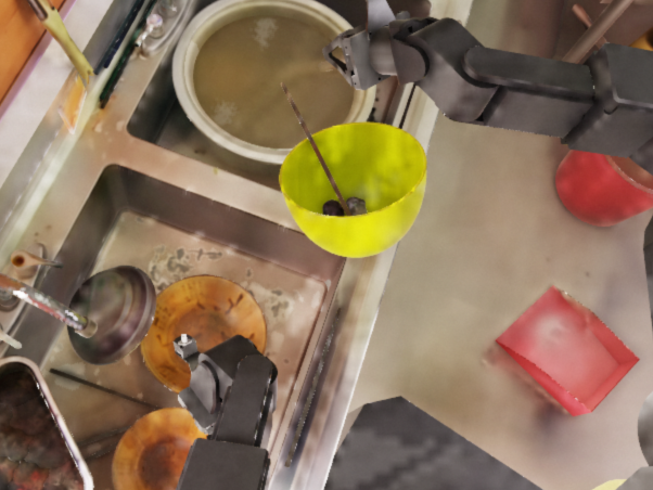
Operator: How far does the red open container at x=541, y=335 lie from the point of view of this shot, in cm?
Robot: 187.7 cm
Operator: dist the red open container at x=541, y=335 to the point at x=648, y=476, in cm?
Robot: 132.1 cm
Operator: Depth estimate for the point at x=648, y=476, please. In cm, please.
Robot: 59.7 cm
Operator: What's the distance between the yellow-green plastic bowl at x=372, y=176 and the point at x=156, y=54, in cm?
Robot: 42.0 cm
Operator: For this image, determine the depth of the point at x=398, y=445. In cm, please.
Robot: 145.6 cm
